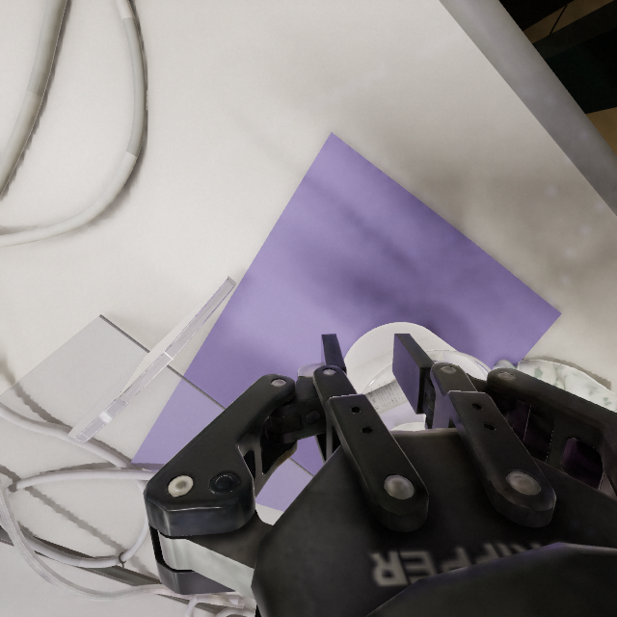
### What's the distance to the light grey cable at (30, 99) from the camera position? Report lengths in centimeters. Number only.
20.8

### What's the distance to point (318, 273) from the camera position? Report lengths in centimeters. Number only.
27.1

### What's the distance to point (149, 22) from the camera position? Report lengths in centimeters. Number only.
21.0

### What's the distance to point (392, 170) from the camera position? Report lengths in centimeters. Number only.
25.5

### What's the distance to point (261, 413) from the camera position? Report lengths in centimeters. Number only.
10.2

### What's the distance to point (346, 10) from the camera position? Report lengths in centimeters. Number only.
21.9

